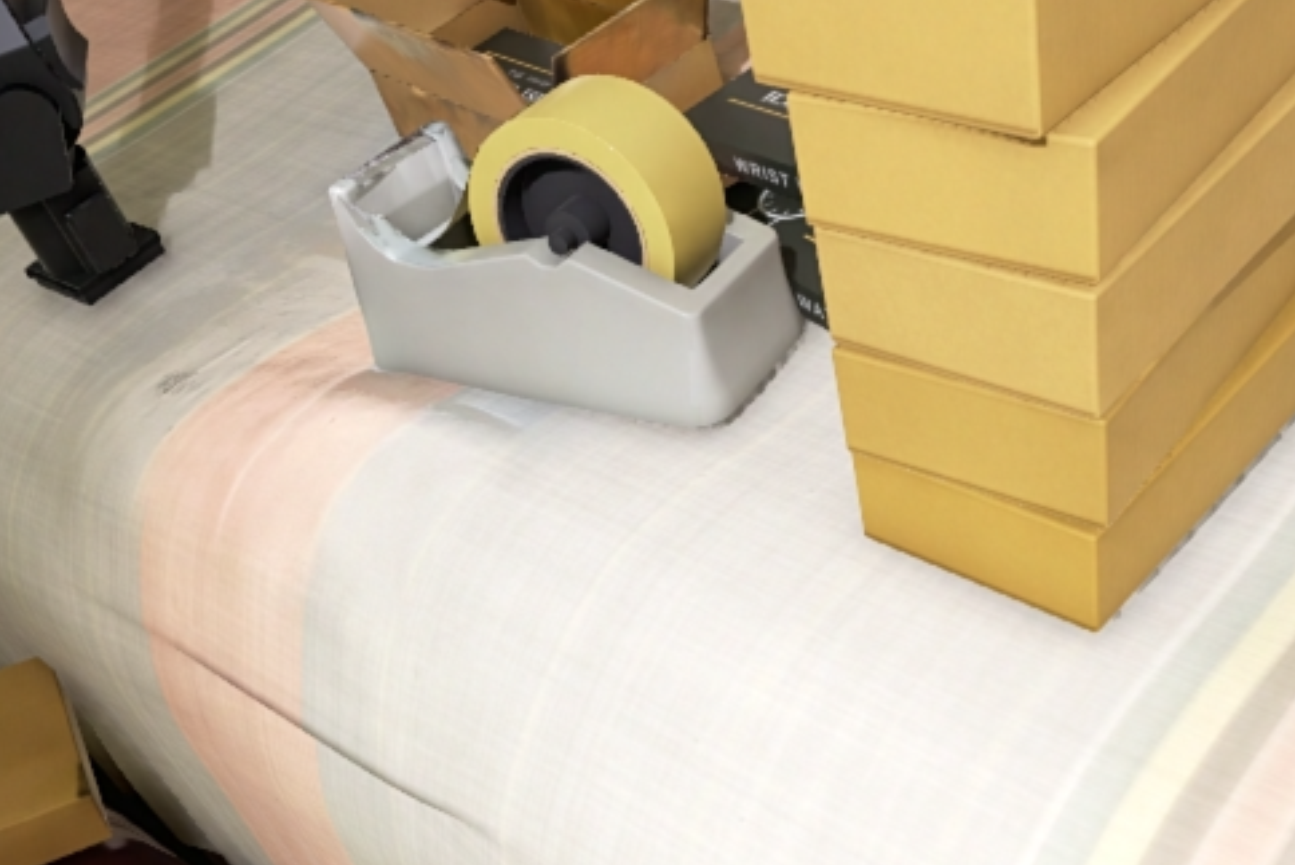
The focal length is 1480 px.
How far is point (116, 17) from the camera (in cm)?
122.9
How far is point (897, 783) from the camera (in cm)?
50.7
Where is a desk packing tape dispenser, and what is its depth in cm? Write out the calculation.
Location: (707, 349)
Edges: (340, 231), (802, 323)
Apparent size = sqrt((802 - 340)^2 + (323 - 231)^2) = 471 px
Actual size: about 21.7 cm
Depth = focal length * actual size / apparent size = 1480 * 21.7 / 471 = 68.2 cm
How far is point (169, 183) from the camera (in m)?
0.985
